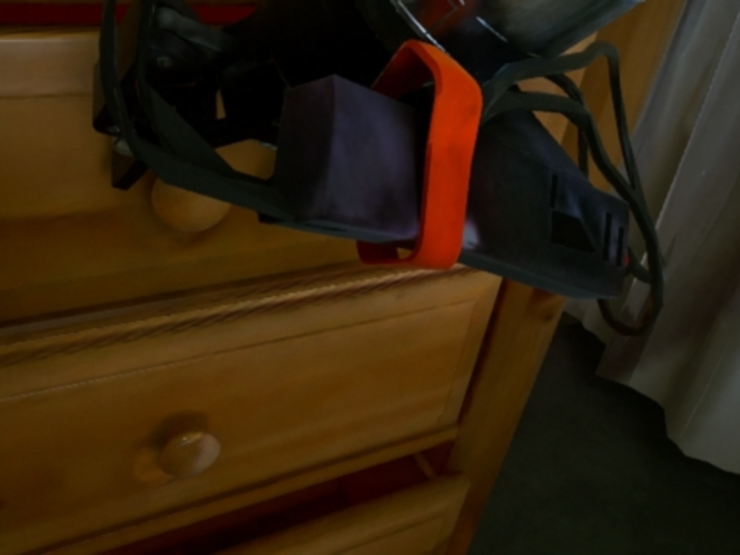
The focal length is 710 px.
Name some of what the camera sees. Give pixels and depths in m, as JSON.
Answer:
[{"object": "drawer", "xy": [218, 413], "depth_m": 0.519}]

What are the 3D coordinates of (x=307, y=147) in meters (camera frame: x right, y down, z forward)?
(-0.015, -0.031, 0.169)

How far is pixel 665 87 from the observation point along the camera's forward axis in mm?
1071

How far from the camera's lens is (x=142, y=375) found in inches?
18.29

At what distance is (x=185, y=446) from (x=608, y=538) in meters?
0.811

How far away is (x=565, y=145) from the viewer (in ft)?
1.688

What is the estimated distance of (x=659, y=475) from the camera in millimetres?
1180

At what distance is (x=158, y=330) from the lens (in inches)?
17.71

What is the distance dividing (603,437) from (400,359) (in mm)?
786

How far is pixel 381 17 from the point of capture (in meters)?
0.210

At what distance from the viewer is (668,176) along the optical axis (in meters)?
1.100

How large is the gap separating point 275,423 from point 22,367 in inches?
7.67

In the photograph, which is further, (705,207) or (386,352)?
(705,207)

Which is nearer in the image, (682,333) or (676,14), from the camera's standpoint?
(676,14)

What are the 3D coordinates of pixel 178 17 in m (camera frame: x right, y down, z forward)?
(-0.066, -0.089, 0.245)

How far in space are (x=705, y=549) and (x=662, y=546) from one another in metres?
0.070

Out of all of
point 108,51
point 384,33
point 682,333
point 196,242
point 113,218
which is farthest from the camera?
point 682,333

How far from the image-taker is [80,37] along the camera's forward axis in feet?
1.034
